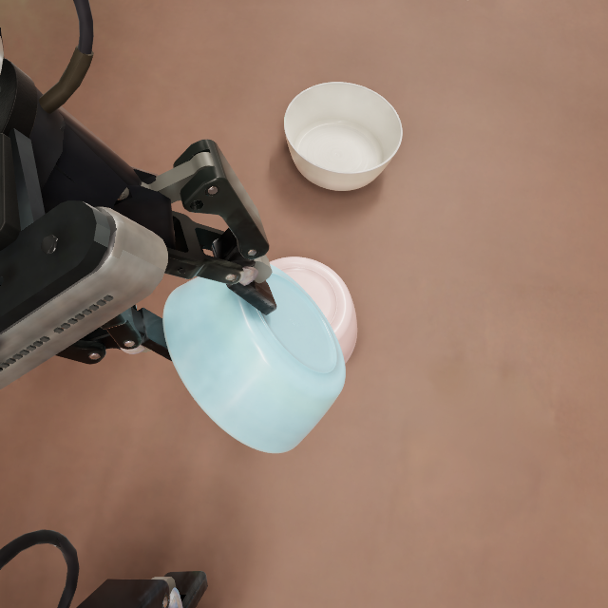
depth of the white bowl located at (317, 124)
Answer:
77.6 centimetres
depth of point (337, 79)
Answer:
81.7 centimetres
depth of point (505, 101)
Answer:
82.4 centimetres
depth of point (47, 455)
Answer:
58.9 centimetres
